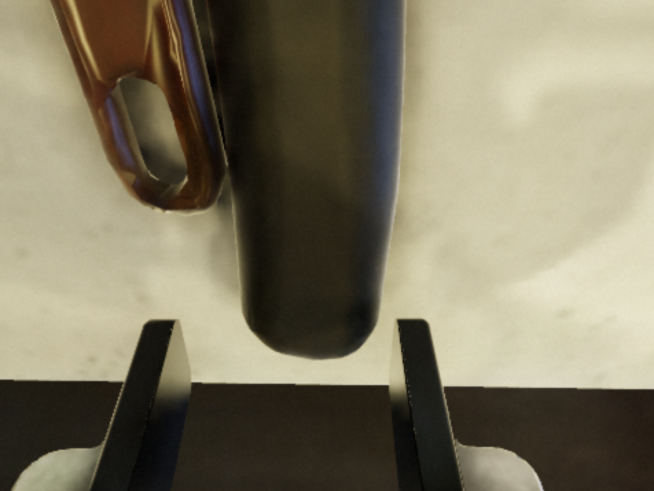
<question>How far is the scraper at column 125, row 29 from me, looking through this camera?</question>
<answer>0.082 m</answer>
<question>How far is the point at column 482, row 341 from me, looking through this camera?</question>
<answer>0.139 m</answer>
<question>How far is the point at column 322, row 11 from me, looking through this camera?</question>
<answer>0.072 m</answer>
<question>How far is the knife at column 333, row 63 from me, looking through this camera?</question>
<answer>0.077 m</answer>
<question>How far is the point at column 316, row 395 from me, looking through this camera?</question>
<answer>0.343 m</answer>
